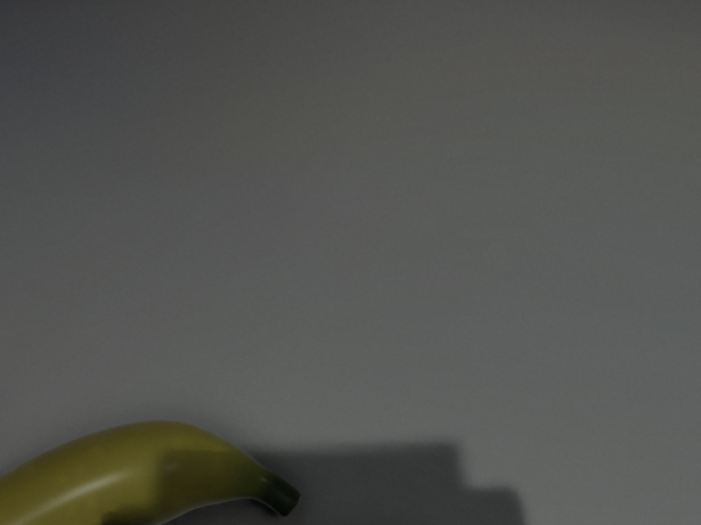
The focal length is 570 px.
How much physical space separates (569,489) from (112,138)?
268 mm

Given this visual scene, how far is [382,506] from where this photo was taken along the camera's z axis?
0.20 metres

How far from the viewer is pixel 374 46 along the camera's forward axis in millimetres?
348

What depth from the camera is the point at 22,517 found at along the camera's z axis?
0.17 metres

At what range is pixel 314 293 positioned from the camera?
0.824ft

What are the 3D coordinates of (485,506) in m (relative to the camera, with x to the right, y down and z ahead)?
(0.047, 0.086, 0.205)

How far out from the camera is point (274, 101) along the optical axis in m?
0.32

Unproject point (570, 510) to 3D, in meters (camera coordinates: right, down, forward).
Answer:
(0.077, 0.087, 0.205)

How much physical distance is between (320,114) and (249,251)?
97 mm

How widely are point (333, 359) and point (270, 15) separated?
0.790 feet

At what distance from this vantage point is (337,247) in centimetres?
26.5

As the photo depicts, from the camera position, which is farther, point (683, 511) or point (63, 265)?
point (63, 265)

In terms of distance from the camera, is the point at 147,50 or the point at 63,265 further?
the point at 147,50

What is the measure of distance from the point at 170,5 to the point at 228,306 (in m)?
0.23

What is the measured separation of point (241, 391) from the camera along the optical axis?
0.742 feet

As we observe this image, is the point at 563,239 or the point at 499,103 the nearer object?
the point at 563,239

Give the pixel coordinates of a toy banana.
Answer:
(119,502)

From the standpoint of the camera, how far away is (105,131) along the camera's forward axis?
0.995 ft
